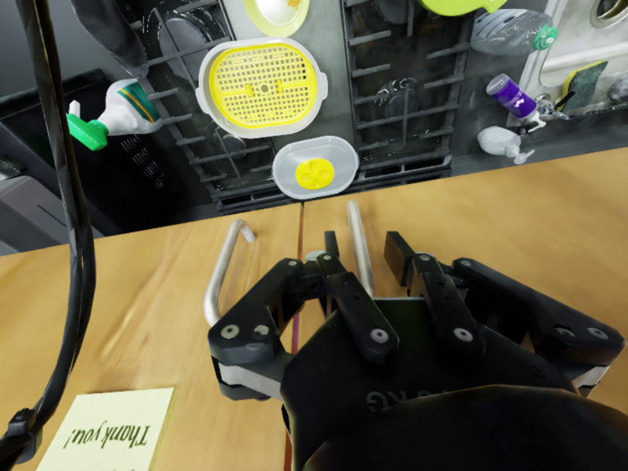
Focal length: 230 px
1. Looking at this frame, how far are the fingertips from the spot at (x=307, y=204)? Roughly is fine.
11 centimeters
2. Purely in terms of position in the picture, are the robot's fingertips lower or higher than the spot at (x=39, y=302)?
Higher
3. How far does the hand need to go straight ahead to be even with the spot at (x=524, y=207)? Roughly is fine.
4 centimeters
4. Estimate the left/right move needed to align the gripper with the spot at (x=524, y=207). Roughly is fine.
Right by 15 centimeters
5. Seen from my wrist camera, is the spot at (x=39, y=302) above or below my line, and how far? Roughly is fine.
Down by 9 centimeters
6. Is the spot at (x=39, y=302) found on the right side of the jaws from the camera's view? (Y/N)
N
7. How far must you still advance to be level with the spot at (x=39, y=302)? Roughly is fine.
4 centimeters
